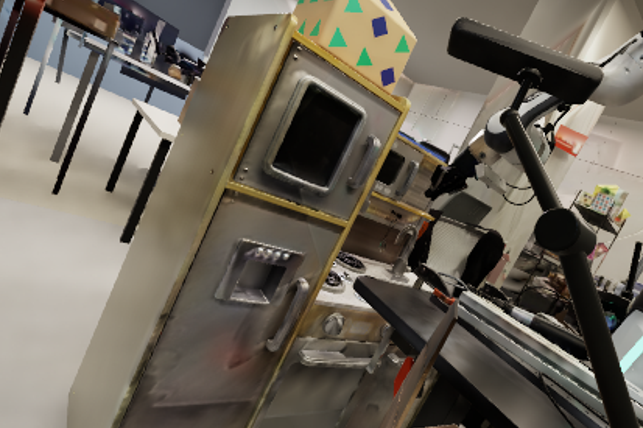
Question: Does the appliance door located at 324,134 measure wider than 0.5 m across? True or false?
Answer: false

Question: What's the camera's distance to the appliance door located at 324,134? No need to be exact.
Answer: 0.68 m

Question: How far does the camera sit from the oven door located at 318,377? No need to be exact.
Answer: 0.94 m

